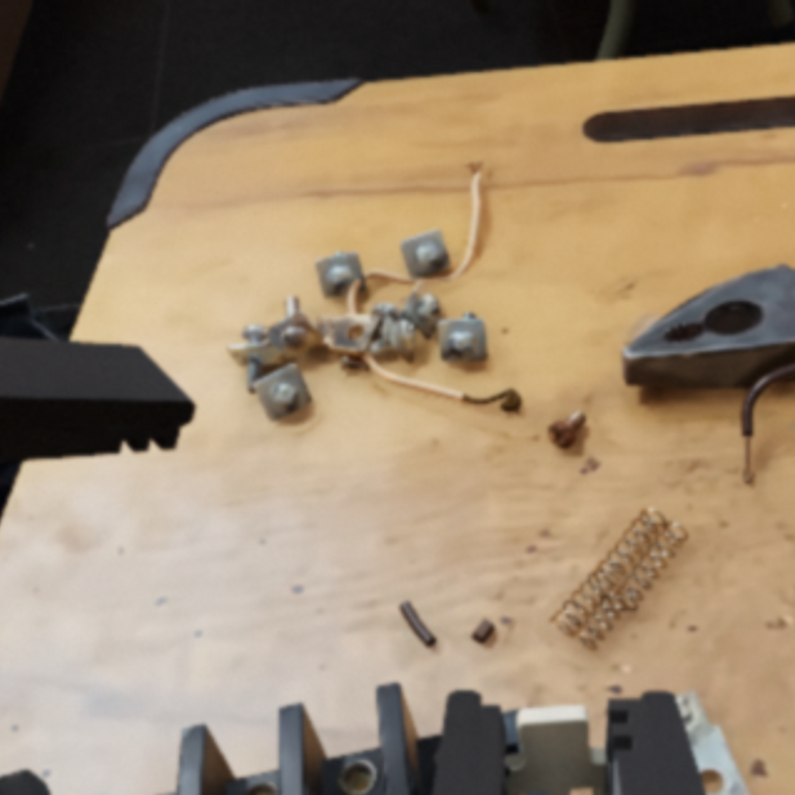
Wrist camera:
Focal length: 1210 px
Question: Fingertips: closer than 10 cm to the terminal screw located at (282,395)? (Y/N)
Answer: N

Question: What is the distance that the fingertips are from the pliers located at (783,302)?
Answer: 20.5 cm

